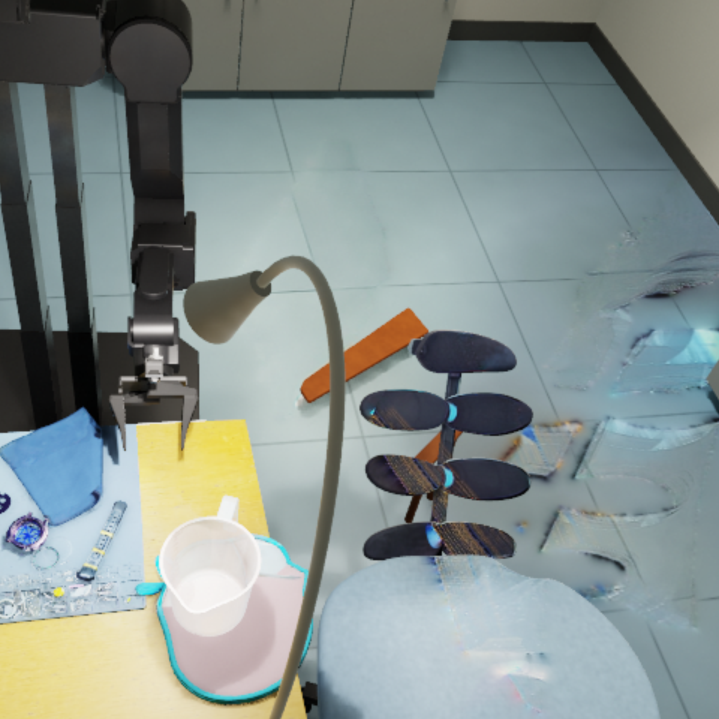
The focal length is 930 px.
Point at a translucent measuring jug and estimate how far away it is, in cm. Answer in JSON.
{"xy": [195, 560], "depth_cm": 127.0}
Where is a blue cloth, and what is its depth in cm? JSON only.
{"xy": [50, 457], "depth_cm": 138.8}
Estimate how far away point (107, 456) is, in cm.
140.8
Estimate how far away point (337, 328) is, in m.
0.735
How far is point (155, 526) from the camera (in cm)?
134.3
